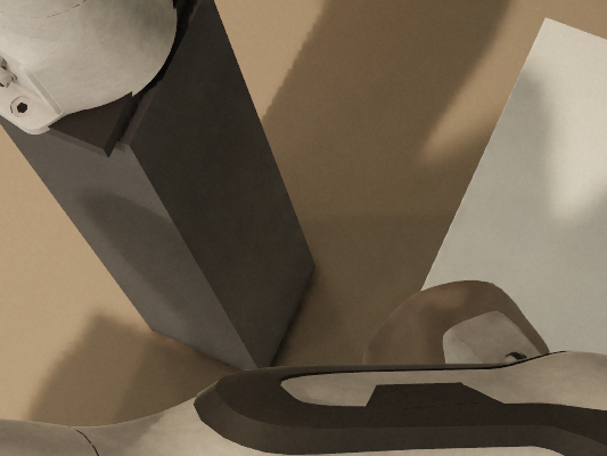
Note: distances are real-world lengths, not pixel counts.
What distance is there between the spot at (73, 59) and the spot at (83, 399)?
2.8 feet

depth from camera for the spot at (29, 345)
7.4 feet

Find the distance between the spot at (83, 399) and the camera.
7.3 feet

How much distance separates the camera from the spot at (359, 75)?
7.6 feet

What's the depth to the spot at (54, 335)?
7.4 feet

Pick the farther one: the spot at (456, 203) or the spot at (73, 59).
the spot at (456, 203)

